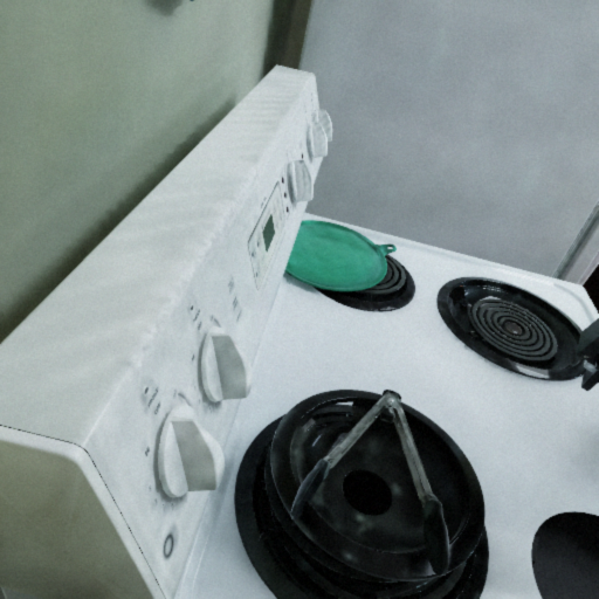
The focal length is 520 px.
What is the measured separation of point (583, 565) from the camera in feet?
1.853

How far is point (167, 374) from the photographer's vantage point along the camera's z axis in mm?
286

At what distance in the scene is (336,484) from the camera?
475 millimetres

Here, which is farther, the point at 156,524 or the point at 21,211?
the point at 21,211

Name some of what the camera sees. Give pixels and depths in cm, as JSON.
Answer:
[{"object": "green disc", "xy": [321, 243], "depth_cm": 85.5}, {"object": "stove knob", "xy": [178, 465], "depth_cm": 28.0}]

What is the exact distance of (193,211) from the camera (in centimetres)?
38.8

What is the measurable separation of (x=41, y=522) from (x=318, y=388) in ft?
1.306

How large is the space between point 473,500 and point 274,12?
0.965m

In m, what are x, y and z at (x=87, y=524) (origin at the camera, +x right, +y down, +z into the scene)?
(-0.095, 0.101, 0.233)

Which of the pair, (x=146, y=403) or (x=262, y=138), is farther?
(x=262, y=138)

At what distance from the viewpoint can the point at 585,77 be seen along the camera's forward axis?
3.169 ft

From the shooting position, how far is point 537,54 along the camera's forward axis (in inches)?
37.57

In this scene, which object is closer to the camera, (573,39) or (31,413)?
(31,413)

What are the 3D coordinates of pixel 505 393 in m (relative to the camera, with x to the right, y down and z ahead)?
(0.272, 0.124, 0.682)

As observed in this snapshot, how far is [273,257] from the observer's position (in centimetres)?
52.4

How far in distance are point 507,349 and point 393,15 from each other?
25.01 inches

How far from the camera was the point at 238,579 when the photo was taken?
0.417 m

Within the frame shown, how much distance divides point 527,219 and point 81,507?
1120mm
